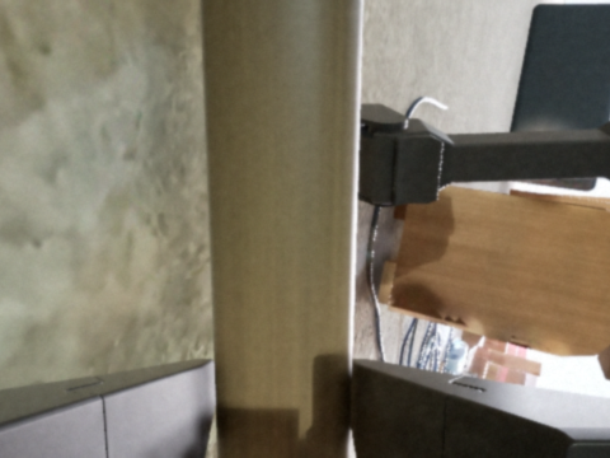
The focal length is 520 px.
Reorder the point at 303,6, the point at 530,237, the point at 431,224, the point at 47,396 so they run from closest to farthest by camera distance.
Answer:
the point at 47,396, the point at 303,6, the point at 530,237, the point at 431,224

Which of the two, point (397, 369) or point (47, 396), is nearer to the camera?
point (47, 396)

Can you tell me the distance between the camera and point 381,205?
51.1cm

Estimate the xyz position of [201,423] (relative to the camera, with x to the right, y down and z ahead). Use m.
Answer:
(-0.019, 0.035, 0.094)

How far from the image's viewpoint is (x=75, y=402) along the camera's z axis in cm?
5.2

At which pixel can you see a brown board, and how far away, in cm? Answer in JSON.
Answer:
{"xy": [609, 355], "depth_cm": 90.7}

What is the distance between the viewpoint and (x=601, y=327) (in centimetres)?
88.4

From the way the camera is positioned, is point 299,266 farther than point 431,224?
No

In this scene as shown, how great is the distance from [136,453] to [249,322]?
0.031 meters

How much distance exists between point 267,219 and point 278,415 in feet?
0.119

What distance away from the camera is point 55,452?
48 millimetres

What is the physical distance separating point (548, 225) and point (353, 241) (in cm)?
91.9

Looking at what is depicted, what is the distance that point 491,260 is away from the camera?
0.954 meters

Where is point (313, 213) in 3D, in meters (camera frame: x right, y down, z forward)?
(0.001, -0.003, 0.089)

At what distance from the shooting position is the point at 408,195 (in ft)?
1.609

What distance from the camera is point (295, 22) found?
0.270 feet

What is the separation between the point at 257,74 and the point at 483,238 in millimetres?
937

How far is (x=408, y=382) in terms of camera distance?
7.0 centimetres
